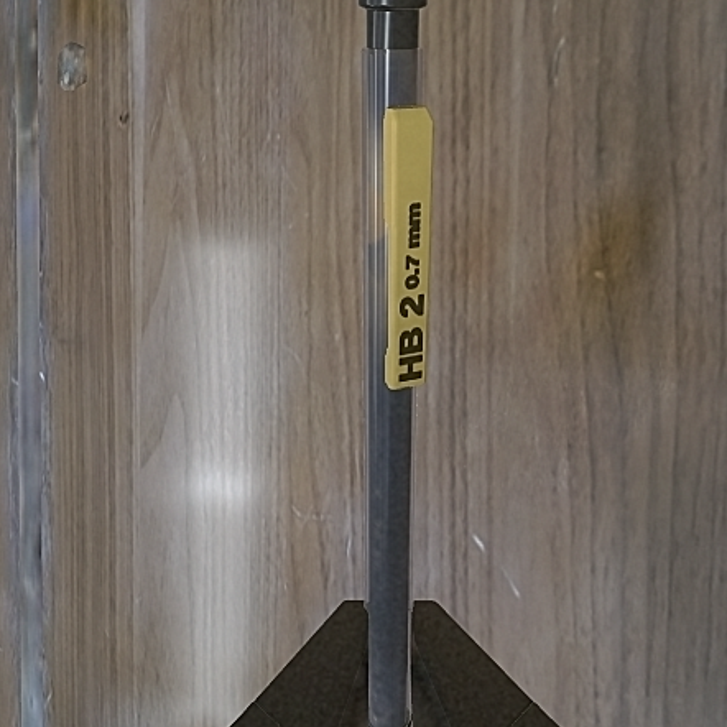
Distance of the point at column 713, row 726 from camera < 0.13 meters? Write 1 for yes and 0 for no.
0

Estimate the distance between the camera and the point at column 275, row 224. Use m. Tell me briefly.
Roughly 0.332 meters from the viewpoint.

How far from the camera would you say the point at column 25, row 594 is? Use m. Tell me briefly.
Depth: 0.442 meters.

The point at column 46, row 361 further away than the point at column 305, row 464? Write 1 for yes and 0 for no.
1

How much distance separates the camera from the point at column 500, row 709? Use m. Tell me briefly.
0.104 meters.

